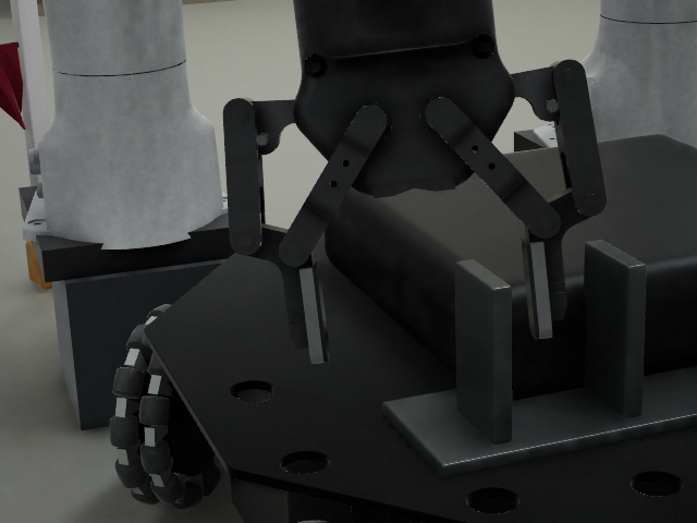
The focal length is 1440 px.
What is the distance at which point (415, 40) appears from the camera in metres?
0.511

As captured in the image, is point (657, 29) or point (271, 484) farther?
point (657, 29)

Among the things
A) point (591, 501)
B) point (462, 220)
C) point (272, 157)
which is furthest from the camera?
point (272, 157)

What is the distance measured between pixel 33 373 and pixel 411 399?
59.2 cm

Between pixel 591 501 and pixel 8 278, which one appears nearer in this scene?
pixel 591 501

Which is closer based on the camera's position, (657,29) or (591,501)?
(591,501)

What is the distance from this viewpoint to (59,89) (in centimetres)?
116.4

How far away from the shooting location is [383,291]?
0.954 meters

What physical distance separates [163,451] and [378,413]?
21.9 centimetres

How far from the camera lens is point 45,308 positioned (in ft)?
4.880

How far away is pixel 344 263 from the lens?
102.6cm

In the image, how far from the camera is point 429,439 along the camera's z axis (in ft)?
2.568

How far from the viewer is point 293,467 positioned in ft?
2.789

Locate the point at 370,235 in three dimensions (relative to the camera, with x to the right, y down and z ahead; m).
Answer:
(0.015, -0.017, 0.965)

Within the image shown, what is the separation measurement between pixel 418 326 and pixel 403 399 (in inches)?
3.07

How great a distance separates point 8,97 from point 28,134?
51 mm

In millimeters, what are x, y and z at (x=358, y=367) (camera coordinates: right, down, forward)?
(6, 67, 901)

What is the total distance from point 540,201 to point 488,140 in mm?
31

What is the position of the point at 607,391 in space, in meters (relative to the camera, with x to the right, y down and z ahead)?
(0.146, 0.074, 0.811)

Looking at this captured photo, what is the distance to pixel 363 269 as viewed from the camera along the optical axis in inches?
38.92

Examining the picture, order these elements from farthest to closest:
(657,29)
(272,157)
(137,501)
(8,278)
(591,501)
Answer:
(272,157) → (8,278) → (657,29) → (137,501) → (591,501)

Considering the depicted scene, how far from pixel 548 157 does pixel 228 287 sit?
0.848 feet

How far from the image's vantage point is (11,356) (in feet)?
4.481
